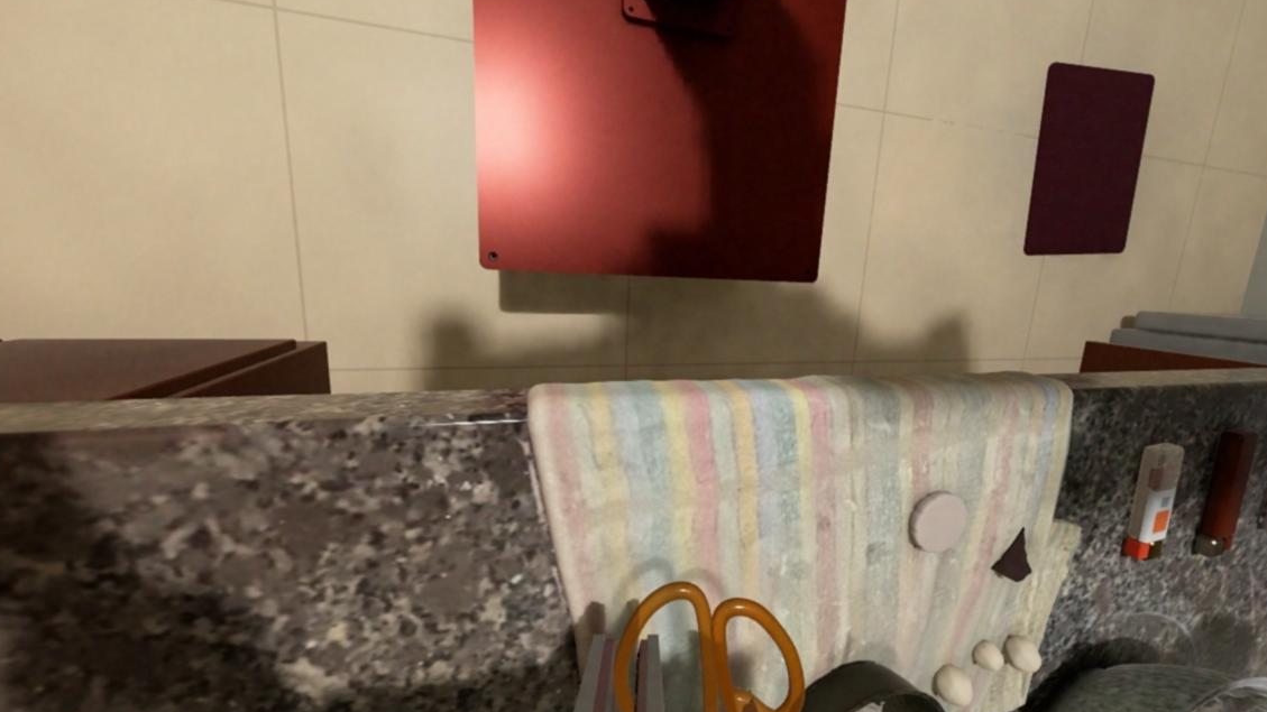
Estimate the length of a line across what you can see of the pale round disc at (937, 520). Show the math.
Actual size ≈ 3.1 cm
Edge pixels: (921, 549), (953, 493)
Size in the image = √((953 - 921)² + (549 - 493)²) = 64 px
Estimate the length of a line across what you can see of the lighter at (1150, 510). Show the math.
Actual size ≈ 7.2 cm
Edge pixels: (1140, 559), (1165, 443)
Size in the image = √((1165 - 1140)² + (559 - 443)²) = 119 px
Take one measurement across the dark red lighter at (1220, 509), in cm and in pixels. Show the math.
Actual size ≈ 8.7 cm
Edge pixels: (1209, 557), (1241, 428)
Size in the image = √((1241 - 1209)² + (557 - 428)²) = 133 px
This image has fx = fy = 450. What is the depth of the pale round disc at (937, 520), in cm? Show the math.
Distance = focal length · actual size / size in the image = 450 · 3.1 / 64 = 21.8 cm
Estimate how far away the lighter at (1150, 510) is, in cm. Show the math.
Distance = focal length · actual size / size in the image = 450 · 7.2 / 119 = 27.2 cm
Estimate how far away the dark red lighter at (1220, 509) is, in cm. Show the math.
Distance = focal length · actual size / size in the image = 450 · 8.7 / 133 = 29.4 cm
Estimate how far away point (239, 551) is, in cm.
14.7
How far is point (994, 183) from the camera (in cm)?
119.2
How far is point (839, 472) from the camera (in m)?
0.20
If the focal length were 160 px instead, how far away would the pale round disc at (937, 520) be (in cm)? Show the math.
Distance = focal length · actual size / size in the image = 160 · 3.1 / 64 = 7.8 cm
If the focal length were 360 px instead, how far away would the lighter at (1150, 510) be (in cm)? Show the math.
Distance = focal length · actual size / size in the image = 360 · 7.2 / 119 = 21.8 cm
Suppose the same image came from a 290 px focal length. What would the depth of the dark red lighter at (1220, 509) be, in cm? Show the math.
Distance = focal length · actual size / size in the image = 290 · 8.7 / 133 = 19.0 cm
